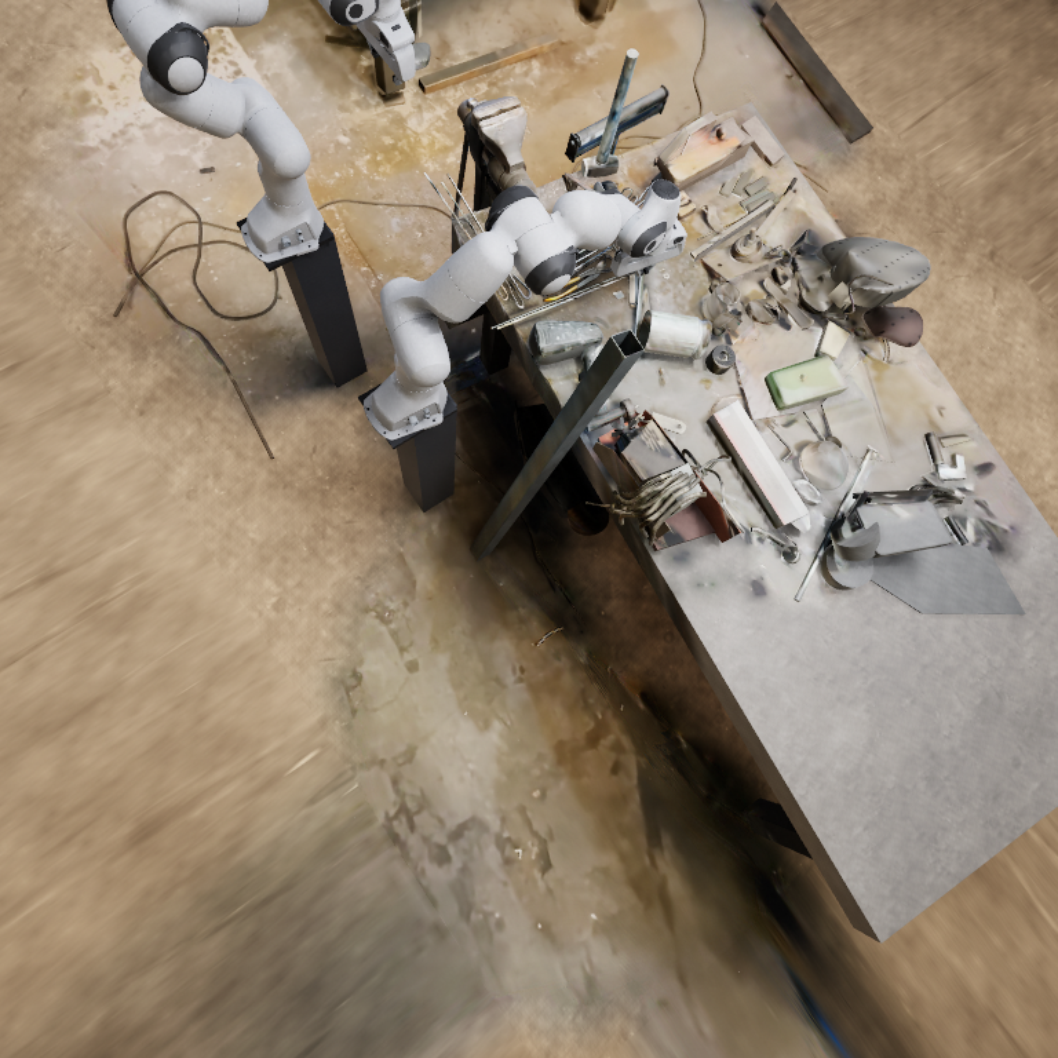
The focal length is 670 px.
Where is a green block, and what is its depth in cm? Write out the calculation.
Pixel: (827, 375)
Edges: (770, 393), (840, 372)
Apparent size = sqrt((840 - 770)^2 + (393 - 372)^2) = 73 px
True size ≈ 21.2 cm
Distance = focal length * true size / apparent size = 670 * 21.2 / 73 = 194.6 cm
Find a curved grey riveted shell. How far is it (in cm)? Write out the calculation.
Pixel: (864, 261)
Edges: (843, 238), (922, 330)
Apparent size = sqrt((922 - 843)^2 + (330 - 238)^2) = 121 px
True size ≈ 35.4 cm
Distance = focal length * true size / apparent size = 670 * 35.4 / 121 = 196.0 cm
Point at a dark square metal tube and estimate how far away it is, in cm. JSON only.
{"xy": [606, 376], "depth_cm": 151.0}
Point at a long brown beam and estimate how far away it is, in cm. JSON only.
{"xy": [441, 81], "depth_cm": 304.9}
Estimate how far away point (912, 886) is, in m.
1.624
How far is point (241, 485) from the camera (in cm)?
256.2
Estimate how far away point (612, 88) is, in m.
3.207
